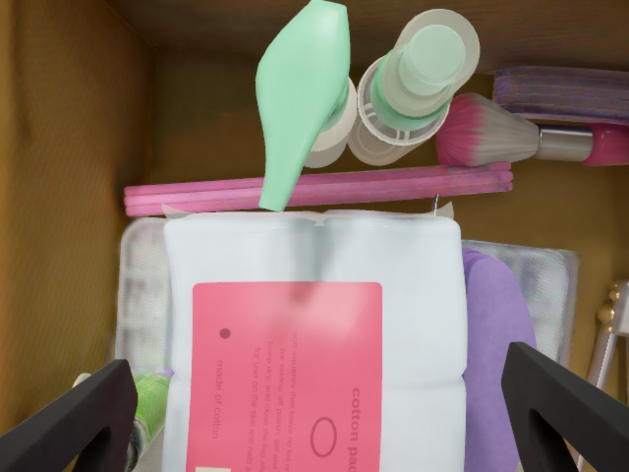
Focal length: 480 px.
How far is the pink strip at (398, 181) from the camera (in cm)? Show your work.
Actual span: about 1.3 cm
Edges: (397, 168), (400, 199)
Span in the image = sqrt((400 - 397)^2 + (199 - 168)^2) = 31 px
Depth = focal length * actual span / span in the image = 480 * 1.3 / 31 = 20.1 cm
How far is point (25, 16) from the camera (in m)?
0.129
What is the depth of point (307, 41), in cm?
9.8
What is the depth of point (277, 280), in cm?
14.9
